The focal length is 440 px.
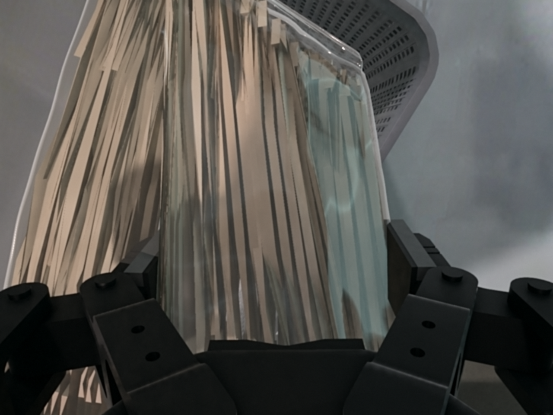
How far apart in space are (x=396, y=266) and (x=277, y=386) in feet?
0.22

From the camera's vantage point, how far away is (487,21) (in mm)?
317

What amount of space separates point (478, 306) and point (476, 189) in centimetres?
25.3

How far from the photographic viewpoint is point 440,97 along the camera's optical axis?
32.5 cm

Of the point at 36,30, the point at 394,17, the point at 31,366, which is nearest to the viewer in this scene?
the point at 31,366

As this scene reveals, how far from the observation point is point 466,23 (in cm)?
31.7

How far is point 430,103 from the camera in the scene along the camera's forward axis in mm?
325

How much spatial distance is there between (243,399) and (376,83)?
9.27 inches

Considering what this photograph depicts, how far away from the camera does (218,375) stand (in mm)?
79

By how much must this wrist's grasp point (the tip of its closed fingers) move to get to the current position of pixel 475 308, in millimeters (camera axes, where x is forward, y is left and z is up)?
(-50, -45, -10)

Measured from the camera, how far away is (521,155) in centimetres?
33.0

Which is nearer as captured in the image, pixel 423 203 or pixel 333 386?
pixel 333 386

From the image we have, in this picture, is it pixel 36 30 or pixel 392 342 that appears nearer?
pixel 392 342

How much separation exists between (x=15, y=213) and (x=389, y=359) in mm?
338

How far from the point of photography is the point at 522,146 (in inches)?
12.97

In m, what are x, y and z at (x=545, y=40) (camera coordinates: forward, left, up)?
(0.319, -0.193, 0.120)

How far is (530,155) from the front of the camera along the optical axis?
33.0 centimetres

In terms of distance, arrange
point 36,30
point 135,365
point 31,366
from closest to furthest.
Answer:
point 135,365 → point 31,366 → point 36,30

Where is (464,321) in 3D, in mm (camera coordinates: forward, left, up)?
(83, -35, -21)

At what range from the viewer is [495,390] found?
116.9cm

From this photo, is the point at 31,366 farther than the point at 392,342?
Yes

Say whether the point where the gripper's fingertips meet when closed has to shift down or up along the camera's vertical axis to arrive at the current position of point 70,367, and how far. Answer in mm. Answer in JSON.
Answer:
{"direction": "down", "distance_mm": 25}

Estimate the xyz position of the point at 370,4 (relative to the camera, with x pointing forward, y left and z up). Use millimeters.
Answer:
(207, -44, 95)

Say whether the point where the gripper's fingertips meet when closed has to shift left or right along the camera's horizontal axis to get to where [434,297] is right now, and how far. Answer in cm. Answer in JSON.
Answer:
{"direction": "right", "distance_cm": 3.4}

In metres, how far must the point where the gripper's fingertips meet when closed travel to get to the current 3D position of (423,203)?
0.21

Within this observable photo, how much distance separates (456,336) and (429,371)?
12mm

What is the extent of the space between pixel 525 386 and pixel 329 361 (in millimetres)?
52
